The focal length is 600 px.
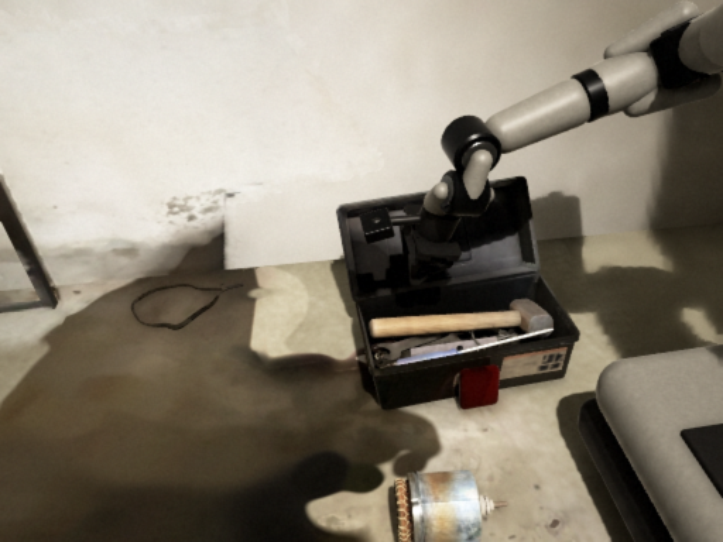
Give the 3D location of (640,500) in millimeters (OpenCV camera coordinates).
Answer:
(319, 262, 684)

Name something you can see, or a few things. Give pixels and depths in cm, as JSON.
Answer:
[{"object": "rusty metal cylinder", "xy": [445, 503], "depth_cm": 72.3}, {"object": "largest spanner", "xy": [413, 343], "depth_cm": 100.8}, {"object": "hammer", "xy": [381, 328], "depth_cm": 97.1}]

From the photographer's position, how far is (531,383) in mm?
965

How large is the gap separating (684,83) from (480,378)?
1.566 feet

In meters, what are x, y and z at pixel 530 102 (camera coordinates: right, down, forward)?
(0.211, -0.211, 0.747)

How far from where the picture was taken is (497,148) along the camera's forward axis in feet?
2.462

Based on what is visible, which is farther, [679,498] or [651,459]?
[651,459]

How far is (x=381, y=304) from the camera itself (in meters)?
1.030

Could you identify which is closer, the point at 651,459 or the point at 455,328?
the point at 651,459

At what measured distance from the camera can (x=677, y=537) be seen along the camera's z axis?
604 mm

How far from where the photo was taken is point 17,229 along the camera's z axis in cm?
115.2

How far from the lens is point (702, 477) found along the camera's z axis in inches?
23.73

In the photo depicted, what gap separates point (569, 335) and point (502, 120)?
1.226 feet

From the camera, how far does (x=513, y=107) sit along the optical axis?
75.2 centimetres

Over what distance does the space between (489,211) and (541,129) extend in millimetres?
357

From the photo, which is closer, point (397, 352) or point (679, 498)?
point (679, 498)

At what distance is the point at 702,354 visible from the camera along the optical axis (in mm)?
734

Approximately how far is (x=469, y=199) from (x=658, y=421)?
33.6 centimetres
